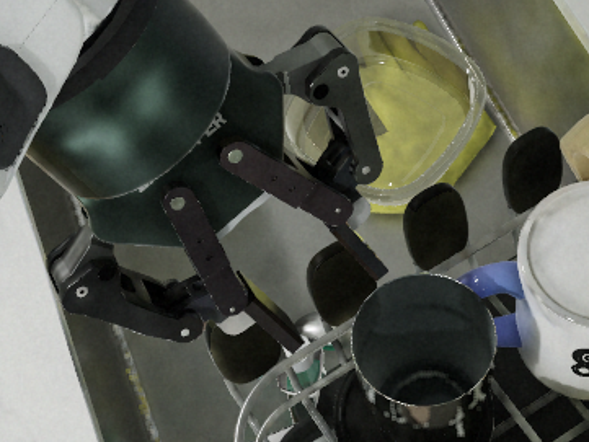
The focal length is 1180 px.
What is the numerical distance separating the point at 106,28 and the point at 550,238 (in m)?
0.293

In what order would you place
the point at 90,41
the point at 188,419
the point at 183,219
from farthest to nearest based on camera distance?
1. the point at 188,419
2. the point at 183,219
3. the point at 90,41

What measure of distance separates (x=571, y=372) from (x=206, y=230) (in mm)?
258

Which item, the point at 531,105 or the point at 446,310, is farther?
the point at 531,105

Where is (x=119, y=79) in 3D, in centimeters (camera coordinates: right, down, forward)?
(-5.2, -4.3, 35.7)

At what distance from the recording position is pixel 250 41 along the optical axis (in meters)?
1.158

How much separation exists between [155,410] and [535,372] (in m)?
0.425

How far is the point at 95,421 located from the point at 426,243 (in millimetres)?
244

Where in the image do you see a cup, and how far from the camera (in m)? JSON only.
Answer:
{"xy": [418, 335], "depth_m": 0.615}

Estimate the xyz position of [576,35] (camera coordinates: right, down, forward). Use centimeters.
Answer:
(20.3, -13.4, 84.1)

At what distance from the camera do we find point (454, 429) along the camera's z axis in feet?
1.880

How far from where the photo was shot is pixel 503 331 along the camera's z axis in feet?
2.066

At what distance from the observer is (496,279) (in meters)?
0.575

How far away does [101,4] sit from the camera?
339mm

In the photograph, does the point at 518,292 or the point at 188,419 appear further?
the point at 188,419

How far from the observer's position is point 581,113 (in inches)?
35.43

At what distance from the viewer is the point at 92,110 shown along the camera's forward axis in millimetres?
358

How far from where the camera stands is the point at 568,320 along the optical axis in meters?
0.551
